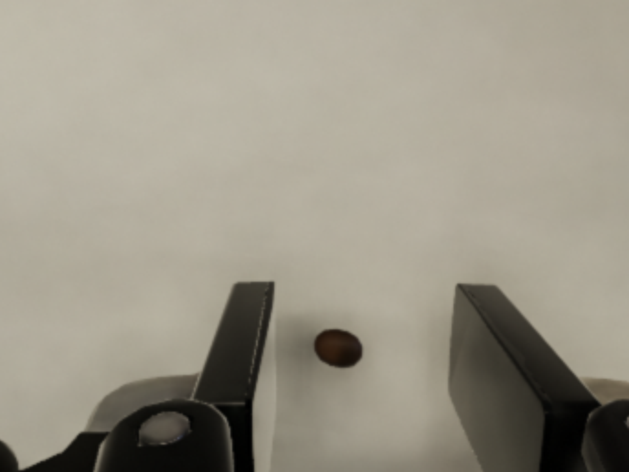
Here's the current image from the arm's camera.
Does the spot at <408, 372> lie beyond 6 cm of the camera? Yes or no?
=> Yes
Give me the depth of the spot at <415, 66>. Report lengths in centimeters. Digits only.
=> 11.3
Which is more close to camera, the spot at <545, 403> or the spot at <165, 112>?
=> spot at <545, 403>
